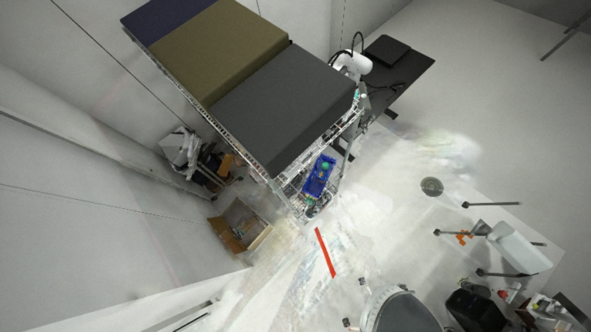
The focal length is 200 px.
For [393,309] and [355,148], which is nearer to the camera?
[393,309]

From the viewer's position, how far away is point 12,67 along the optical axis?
106.7 cm

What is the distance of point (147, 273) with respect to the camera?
89.0 cm

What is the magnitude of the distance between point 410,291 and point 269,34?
5.089ft

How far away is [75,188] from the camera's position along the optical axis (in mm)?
886

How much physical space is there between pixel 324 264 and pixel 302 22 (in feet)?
8.271

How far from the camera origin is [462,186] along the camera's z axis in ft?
7.141

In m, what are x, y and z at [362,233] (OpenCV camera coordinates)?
(0.693, 0.701, 2.115)

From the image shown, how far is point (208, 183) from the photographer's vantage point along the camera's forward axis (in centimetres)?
231.4

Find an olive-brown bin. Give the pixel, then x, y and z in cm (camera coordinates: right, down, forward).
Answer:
(193, 58), at (-42.3, -44.8, 84.2)

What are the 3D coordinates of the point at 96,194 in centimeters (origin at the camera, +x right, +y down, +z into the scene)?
(-94.7, 13.4, 96.7)

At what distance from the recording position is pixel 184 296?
1.339 m

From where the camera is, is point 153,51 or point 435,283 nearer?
point 153,51

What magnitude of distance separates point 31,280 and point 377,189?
236.5cm

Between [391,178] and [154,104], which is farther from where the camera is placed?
[391,178]

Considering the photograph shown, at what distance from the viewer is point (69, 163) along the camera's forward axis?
95.9 cm

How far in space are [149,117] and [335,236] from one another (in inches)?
81.31

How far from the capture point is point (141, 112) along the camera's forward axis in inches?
65.21

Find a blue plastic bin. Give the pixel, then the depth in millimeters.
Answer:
(309, 184), 1625 millimeters

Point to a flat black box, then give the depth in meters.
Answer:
(383,48), 1.971 meters
